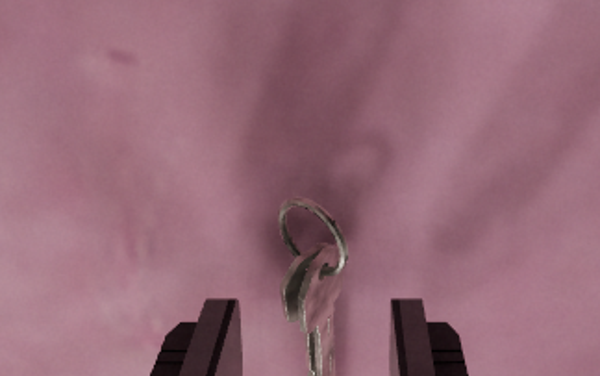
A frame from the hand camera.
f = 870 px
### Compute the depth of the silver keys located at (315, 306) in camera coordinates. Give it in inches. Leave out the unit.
7.4

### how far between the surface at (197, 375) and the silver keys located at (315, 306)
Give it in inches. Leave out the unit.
1.4

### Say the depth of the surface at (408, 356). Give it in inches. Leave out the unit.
6.5

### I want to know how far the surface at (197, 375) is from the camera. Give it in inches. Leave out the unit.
6.4

